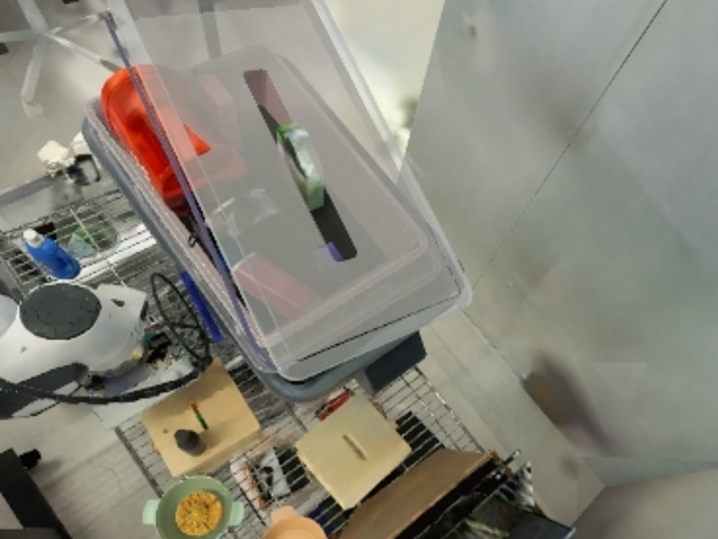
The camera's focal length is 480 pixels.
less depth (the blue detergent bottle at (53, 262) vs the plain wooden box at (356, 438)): the plain wooden box
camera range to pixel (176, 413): 0.833 meters
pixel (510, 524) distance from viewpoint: 0.630 meters
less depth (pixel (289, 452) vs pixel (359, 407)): pixel (359, 407)
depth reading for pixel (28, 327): 0.566 meters
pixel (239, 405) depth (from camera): 0.847 meters
